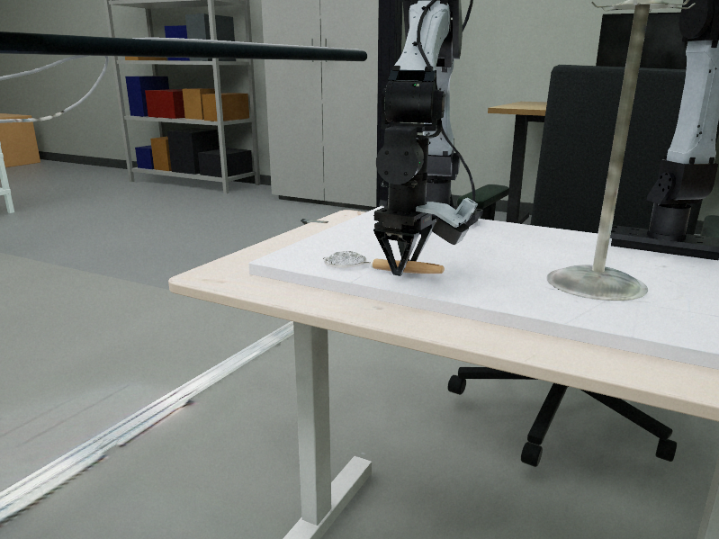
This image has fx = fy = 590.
- Between the spot at pixel [451, 60] and the silver metal stand at [621, 285], which is further from where the shot was taken? Tell me briefly.
- The spot at pixel [451, 60] lies farther out.
- which is nearer, the spot at pixel [406, 220] or the spot at pixel [597, 202]
Tell me briefly.
- The spot at pixel [406, 220] is closest.
- the spot at pixel [606, 212] or the spot at pixel [615, 408] nearer to camera
Tell me briefly.
- The spot at pixel [606, 212] is the nearer one.
- Based on this photo, what's the distance between the silver metal stand at [621, 285] and the spot at pixel [694, 238] (centimeters)? A rough figure will do. Tell me briefly.
- Roughly 32 cm in a straight line.
- The spot at pixel [635, 167]: less than 400 cm from camera? Yes or no?
- yes
- From this vantage point, how far off is the spot at pixel [694, 238] (centimeters)? A rough figure will do. Tell me briefly.
- I'd estimate 107 cm.
